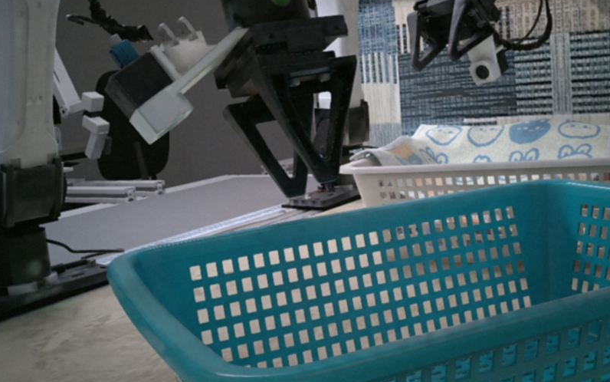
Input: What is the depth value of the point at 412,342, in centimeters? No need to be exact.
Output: 26 cm
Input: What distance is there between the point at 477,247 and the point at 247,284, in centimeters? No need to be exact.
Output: 30 cm
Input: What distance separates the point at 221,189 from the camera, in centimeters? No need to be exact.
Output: 159 cm
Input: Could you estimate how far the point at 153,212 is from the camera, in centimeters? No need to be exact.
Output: 135 cm
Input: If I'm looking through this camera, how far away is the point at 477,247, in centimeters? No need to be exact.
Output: 55 cm
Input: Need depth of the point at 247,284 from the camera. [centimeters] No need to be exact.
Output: 79 cm
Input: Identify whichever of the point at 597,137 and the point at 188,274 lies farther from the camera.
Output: The point at 597,137
